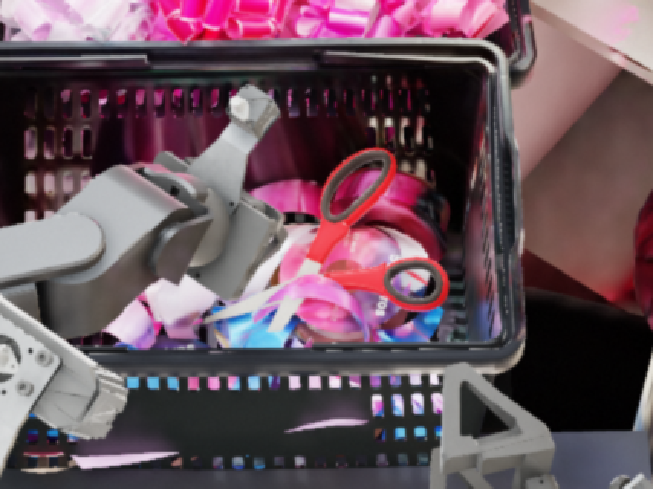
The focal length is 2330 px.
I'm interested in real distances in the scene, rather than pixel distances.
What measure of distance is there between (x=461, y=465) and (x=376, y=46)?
1.657ft

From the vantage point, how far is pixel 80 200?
152.0 centimetres

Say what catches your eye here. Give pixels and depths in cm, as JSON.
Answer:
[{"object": "red handled scissors", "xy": [323, 242], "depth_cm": 185.6}, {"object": "loose lilac ribbon", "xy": [298, 286], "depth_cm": 184.5}]

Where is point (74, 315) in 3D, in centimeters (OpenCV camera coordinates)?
(-16.3, 4.6, 150.5)

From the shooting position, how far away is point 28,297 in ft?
4.838

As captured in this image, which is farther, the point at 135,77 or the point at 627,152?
the point at 627,152

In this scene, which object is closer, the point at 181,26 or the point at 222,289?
the point at 222,289

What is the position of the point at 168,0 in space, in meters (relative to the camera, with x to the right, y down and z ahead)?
(-0.122, -0.189, 1.806)

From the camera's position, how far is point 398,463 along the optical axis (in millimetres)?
1833

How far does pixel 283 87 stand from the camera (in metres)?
1.832

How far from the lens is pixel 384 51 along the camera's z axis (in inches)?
71.46

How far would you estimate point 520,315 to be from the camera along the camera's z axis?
5.480ft

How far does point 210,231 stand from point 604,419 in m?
0.765

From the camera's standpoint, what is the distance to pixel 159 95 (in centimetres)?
198.7

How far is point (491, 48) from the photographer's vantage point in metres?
1.810

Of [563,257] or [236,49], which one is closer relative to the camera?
[236,49]

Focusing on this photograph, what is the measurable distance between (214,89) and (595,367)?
575 mm

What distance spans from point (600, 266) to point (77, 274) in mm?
978
